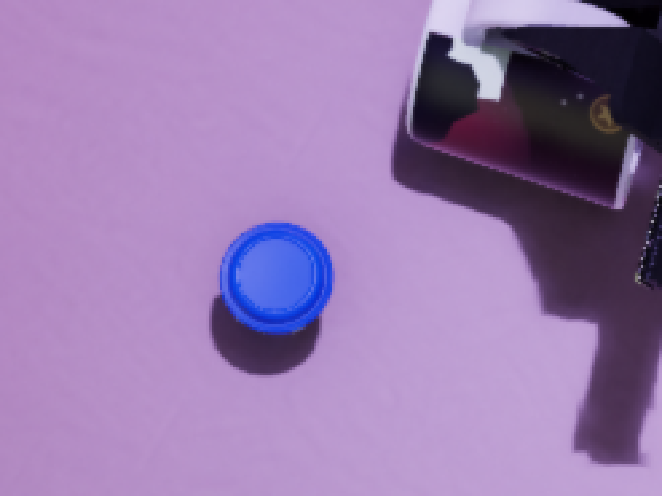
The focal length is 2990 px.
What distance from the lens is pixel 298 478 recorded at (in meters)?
1.02

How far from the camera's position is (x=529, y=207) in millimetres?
1036

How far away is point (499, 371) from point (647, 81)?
0.17 m

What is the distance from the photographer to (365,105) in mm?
1047

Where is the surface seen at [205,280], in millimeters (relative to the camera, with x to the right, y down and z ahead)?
(-43, 11, 1036)

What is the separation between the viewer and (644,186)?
3.399 ft

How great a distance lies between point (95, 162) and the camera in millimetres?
1047

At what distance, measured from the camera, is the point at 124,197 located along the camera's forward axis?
104.4cm

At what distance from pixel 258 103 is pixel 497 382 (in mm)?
130

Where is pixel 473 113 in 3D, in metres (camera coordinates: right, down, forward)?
(0.047, -0.044, 0.980)

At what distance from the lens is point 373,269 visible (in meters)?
1.03

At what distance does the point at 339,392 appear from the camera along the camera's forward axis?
3.361ft

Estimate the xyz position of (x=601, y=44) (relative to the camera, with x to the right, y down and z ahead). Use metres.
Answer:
(0.082, -0.061, 0.897)

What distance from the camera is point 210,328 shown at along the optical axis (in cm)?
103.2
